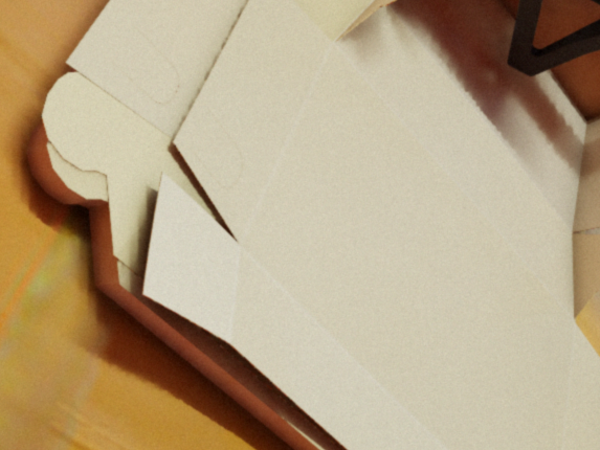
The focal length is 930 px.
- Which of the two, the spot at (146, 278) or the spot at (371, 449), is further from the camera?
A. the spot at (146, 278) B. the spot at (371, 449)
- B. the spot at (371, 449)
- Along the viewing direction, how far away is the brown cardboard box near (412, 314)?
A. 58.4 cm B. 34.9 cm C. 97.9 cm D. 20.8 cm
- B. 34.9 cm
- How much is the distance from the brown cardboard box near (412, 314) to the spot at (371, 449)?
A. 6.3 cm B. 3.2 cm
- A. 6.3 cm
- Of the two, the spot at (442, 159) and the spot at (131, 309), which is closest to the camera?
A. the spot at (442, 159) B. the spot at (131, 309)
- B. the spot at (131, 309)
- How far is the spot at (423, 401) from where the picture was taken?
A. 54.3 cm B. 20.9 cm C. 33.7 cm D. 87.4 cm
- C. 33.7 cm
